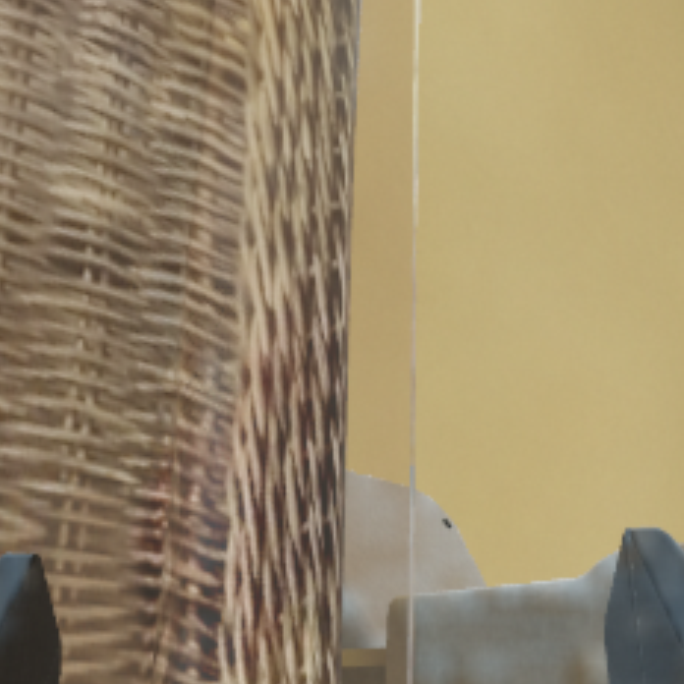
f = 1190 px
I want the one farther from the camera, the point at <623, 579> or the point at <591, 597>.
Options: the point at <591, 597> | the point at <623, 579>
the point at <591, 597>
40 centimetres: is the point at <443, 638> farther than that from the camera?
Options: No | Yes
Yes
Of the point at <28, 638> and the point at <549, 682>, which sits deeper in the scene?
Options: the point at <28, 638> | the point at <549, 682>
the point at <549, 682>
Please tell me the depth of the point at <28, 629> as seen from the camera.
Options: 10 centimetres | 6 centimetres
10 centimetres
How far from the camera would you say the point at <632, 570> is?
Options: 9 centimetres | 15 centimetres
9 centimetres
